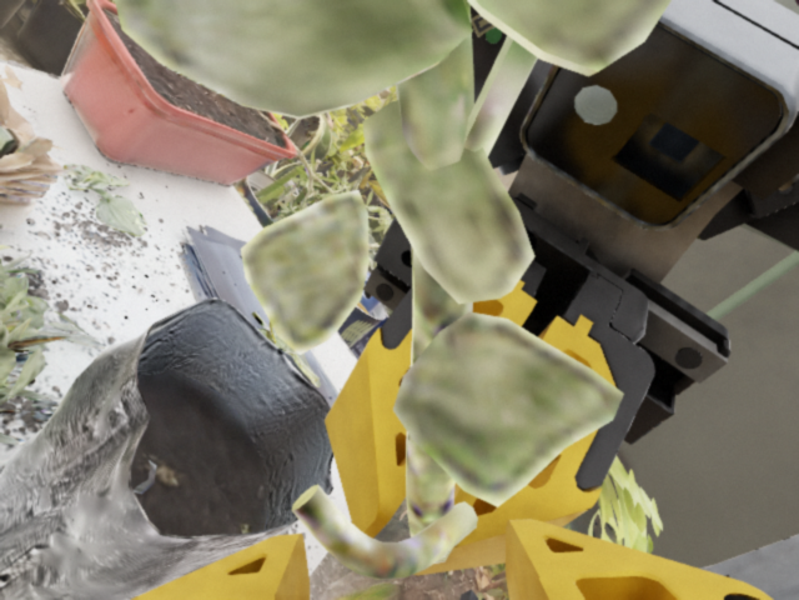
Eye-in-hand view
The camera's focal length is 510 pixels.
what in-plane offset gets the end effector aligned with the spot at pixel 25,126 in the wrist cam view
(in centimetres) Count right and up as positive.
(-22.9, 6.2)
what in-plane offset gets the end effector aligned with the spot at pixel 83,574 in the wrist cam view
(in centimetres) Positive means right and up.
(-11.0, -8.0)
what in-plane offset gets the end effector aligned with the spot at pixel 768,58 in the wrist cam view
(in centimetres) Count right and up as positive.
(6.1, 7.9)
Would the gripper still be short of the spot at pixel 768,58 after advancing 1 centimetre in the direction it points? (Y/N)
Y
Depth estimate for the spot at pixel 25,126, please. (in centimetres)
32.1
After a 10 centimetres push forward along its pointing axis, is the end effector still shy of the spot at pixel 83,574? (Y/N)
N
